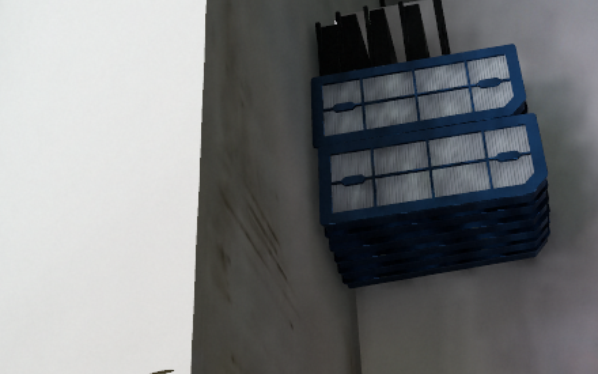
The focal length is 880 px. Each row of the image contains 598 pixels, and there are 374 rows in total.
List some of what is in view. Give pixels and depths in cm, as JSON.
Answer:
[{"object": "blue filter", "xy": [458, 167], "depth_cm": 78.6}]

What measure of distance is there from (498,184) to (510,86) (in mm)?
111

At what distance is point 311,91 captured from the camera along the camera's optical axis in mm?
874

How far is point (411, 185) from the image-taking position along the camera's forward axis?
2.590ft

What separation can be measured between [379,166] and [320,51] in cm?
18.3

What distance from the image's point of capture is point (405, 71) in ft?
2.820

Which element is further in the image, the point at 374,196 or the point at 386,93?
the point at 386,93

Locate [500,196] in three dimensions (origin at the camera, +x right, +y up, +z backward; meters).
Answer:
(0.177, -0.008, -0.755)

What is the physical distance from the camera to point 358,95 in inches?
33.92

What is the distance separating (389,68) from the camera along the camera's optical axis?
2.837 feet

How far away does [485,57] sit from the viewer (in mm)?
843

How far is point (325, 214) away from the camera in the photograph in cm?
79.3

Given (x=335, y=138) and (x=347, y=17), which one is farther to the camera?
(x=347, y=17)

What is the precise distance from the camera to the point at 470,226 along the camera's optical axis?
79.0cm

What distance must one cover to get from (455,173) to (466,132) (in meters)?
0.043

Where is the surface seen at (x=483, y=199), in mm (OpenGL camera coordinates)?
(162, -11, -759)

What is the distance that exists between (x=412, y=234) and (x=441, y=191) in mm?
52

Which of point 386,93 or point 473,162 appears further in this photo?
point 386,93
